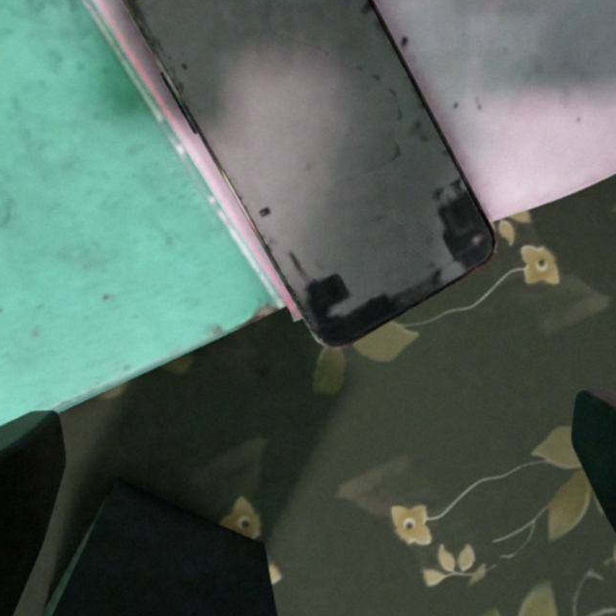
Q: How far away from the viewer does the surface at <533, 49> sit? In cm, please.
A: It's about 25.0 cm away.
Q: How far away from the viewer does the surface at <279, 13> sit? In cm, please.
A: It's about 22.8 cm away.
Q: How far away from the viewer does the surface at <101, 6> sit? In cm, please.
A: It's about 22.7 cm away.
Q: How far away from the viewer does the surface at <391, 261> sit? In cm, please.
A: It's about 24.0 cm away.
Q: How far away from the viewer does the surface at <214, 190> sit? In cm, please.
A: It's about 23.6 cm away.
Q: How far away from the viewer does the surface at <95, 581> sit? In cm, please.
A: It's about 37.1 cm away.
